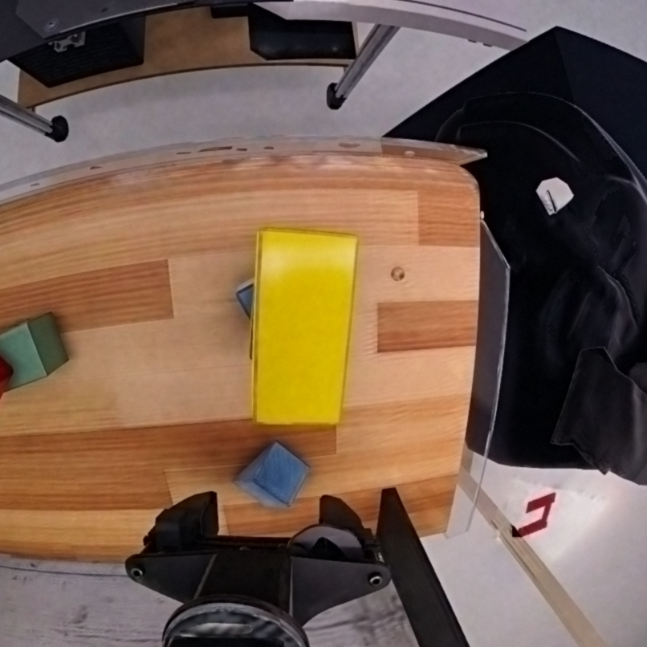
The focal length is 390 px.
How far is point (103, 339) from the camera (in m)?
0.190
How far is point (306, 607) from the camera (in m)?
0.130
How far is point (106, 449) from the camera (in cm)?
21.2
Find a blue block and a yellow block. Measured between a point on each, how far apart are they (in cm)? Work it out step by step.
Blue block: pixel (274, 469), depth ≈ 21.6 cm
Yellow block: pixel (293, 331), depth ≈ 11.3 cm
Gap in the image plane ≈ 6.6 cm
Depth gap = 21.6 - 11.3 = 10.3 cm
Distance = √(gap in the image plane² + depth gap²) = √(6.6² + 10.3²) = 12.2 cm
